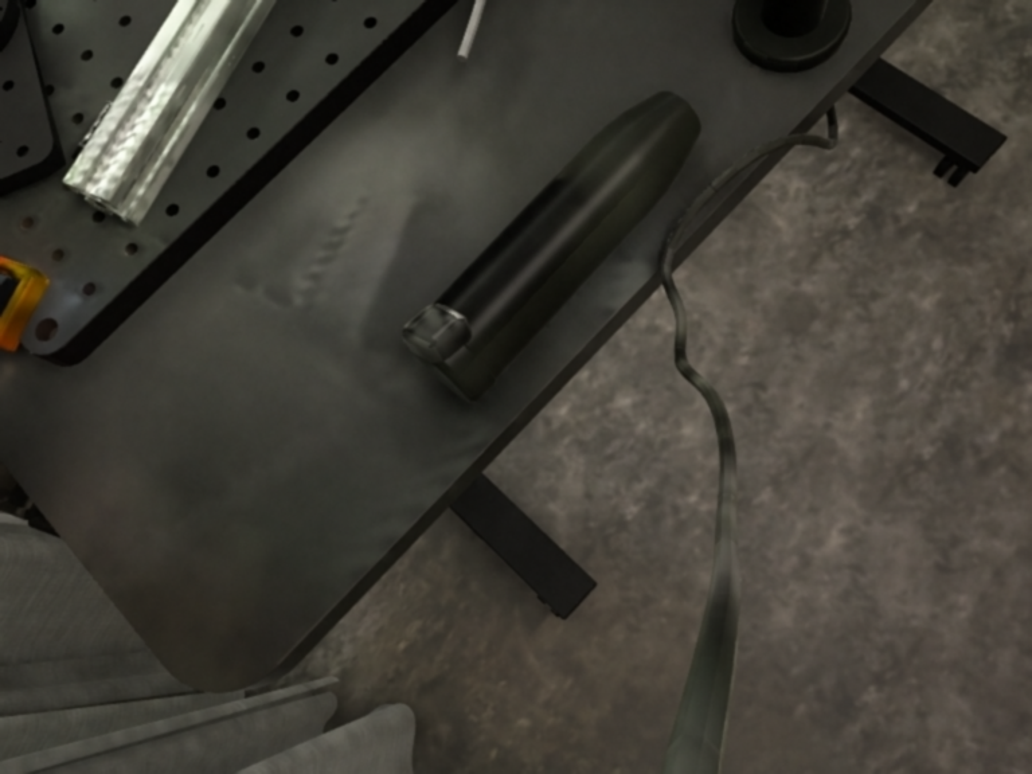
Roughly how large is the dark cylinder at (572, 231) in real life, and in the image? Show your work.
Real size ≈ 15.1 cm
Endpoints: (431, 373), (694, 109)
Apparent size = √((694 - 431)² + (373 - 109)²) = 373 px
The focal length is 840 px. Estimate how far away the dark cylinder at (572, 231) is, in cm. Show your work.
Distance from the camera = focal length × real size / apparent size = 840 × 15.1 / 373 = 34.0 cm
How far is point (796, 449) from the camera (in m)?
1.278
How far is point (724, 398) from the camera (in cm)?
131.7
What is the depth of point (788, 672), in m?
1.184
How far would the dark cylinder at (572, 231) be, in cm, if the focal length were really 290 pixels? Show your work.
Distance from the camera = focal length × real size / apparent size = 290 × 15.1 / 373 = 11.7 cm
